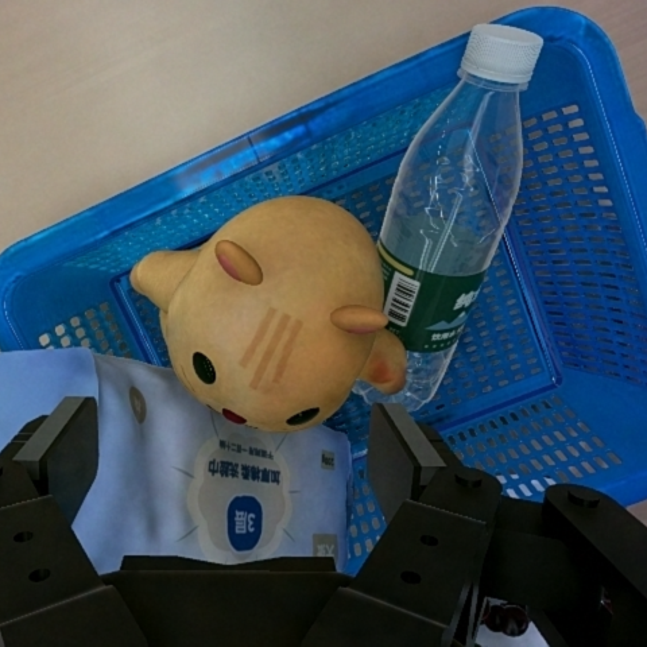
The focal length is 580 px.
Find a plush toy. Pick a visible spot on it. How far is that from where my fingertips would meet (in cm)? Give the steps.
Where the fingertips would meet: at (234, 432), depth: about 15.2 cm
Plush toy: at (252, 337), depth: about 21.5 cm
Ahead = object depth - fingertip depth = 21.5 - 15.2 = 6.3 cm
Right of the fingertips: about 0.3 cm
Down from the fingertips: about -2.3 cm
Distance = sqrt(ahead^2 + right^2 + down^2) = sqrt(6.3^2 + 0.3^2 + (-2.3)^2) = 6.7 cm
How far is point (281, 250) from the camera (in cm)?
21.9
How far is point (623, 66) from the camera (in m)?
0.38
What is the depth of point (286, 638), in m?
0.07
